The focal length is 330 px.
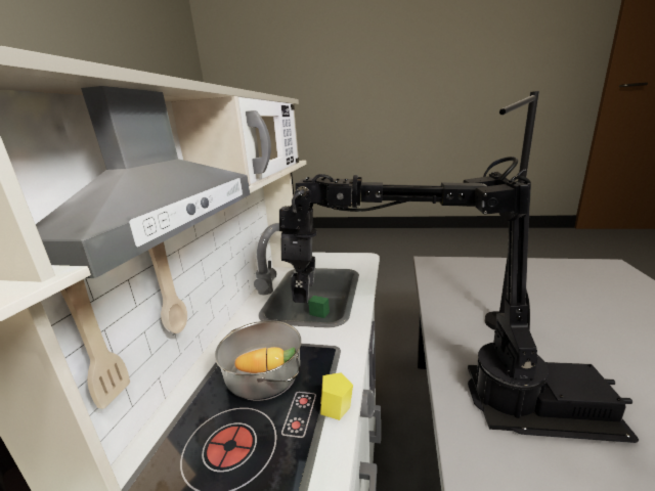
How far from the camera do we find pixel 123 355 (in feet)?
1.276

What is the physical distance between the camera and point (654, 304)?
2.622 ft

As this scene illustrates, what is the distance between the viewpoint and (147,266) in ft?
1.402

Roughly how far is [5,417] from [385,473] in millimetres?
889

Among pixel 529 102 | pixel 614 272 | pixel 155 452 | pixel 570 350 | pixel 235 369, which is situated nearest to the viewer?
pixel 155 452

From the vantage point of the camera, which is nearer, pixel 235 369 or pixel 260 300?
pixel 235 369

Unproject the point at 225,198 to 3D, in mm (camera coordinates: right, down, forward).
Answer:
(-127, -58, 410)

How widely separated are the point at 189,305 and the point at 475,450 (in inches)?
18.91

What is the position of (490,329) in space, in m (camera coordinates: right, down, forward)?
(0.370, 0.191, 0.746)

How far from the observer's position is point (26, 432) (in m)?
0.276

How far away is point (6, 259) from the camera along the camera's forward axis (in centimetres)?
20.8

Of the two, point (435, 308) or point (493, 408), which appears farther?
point (435, 308)

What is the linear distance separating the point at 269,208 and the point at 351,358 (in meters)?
0.434

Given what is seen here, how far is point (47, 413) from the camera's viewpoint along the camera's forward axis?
0.260 m

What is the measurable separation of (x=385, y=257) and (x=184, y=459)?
6.538 feet

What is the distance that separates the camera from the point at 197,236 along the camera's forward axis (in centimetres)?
53.1

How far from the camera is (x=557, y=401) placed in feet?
1.658
